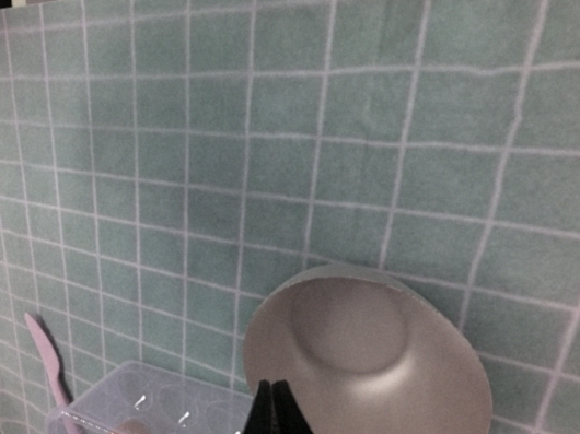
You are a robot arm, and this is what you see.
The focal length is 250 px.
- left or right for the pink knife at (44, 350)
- left
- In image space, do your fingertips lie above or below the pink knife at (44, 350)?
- below
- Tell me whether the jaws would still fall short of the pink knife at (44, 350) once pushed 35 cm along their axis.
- nope
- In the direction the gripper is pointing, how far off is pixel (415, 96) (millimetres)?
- 41 mm
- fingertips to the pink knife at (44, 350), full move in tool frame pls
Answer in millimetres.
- left: 246 mm, then down: 94 mm, then forward: 178 mm
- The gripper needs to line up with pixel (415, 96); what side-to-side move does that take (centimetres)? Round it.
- right: 8 cm
